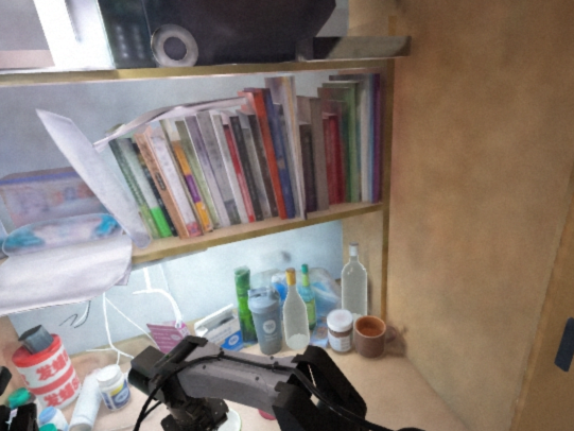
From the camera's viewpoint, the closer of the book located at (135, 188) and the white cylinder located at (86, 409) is the book.
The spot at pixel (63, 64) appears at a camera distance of 64 centimetres.
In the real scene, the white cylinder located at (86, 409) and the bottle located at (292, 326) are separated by 54 centimetres, point to point.
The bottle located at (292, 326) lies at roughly 97 centimetres from the camera.
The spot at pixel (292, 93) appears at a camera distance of 68 centimetres.
